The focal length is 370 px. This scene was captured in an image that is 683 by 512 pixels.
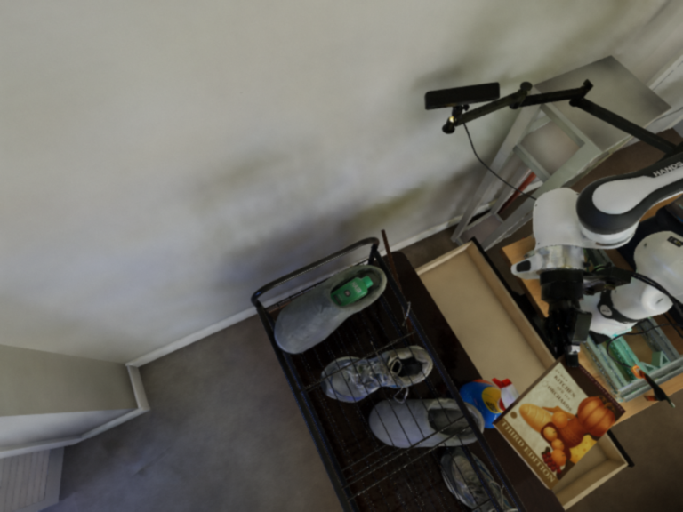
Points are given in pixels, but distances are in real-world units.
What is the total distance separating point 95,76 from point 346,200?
0.814 meters

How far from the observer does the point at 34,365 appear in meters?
1.165

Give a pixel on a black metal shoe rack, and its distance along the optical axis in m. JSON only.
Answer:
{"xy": [332, 476], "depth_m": 0.688}

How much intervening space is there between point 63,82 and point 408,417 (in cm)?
86.1

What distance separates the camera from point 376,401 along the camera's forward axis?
103.0cm

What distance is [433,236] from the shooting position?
2.075m

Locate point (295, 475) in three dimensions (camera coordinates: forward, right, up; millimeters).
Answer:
(1647, -203, -973)

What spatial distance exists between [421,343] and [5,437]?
1.315 metres

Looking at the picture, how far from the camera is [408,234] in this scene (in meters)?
1.929

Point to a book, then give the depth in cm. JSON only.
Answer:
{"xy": [553, 419], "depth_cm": 66.8}

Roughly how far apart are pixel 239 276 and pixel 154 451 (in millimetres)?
952

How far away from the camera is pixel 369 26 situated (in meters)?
0.676

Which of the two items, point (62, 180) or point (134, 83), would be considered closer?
point (134, 83)

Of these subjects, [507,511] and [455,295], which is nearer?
[507,511]

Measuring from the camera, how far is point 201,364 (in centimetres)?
180.4

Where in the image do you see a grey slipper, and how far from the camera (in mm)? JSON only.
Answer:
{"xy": [304, 310], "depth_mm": 729}

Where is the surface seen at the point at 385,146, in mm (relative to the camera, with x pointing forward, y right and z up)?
(1064, 126, 315)

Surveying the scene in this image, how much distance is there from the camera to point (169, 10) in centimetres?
50.6

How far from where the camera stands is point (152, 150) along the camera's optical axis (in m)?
0.704
